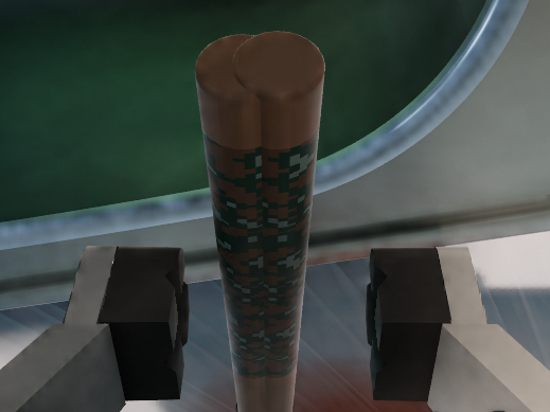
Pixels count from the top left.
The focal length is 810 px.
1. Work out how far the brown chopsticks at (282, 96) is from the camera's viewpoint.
3.2 in
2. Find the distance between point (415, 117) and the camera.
10.7 in
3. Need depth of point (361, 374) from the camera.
15.7 in
